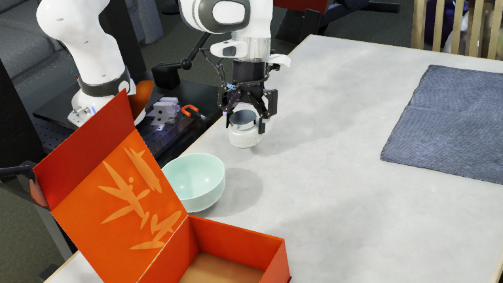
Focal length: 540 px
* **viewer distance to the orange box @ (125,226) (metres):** 0.89
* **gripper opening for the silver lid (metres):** 0.06
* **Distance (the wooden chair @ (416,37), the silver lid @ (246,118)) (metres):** 0.93
